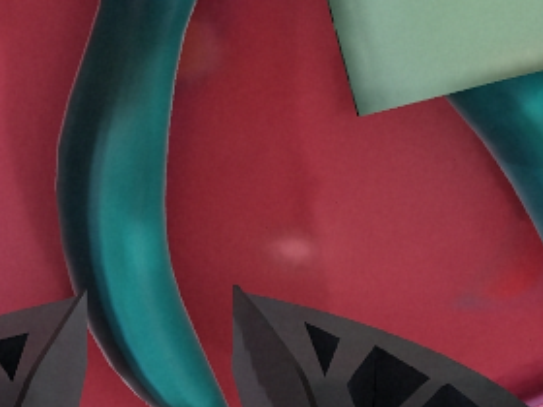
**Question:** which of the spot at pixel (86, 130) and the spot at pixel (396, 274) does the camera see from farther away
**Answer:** The spot at pixel (396, 274).

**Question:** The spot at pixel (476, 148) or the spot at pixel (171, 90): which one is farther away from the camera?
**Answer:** The spot at pixel (476, 148).

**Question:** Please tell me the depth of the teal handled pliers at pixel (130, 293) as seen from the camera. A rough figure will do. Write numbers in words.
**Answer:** Twenty centimetres.

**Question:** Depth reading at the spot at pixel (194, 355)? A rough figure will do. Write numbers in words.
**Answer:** Twenty-one centimetres.

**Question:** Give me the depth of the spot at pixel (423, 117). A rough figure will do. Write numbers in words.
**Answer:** Twenty-two centimetres.

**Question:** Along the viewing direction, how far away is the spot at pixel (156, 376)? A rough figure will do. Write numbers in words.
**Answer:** Twenty-one centimetres.

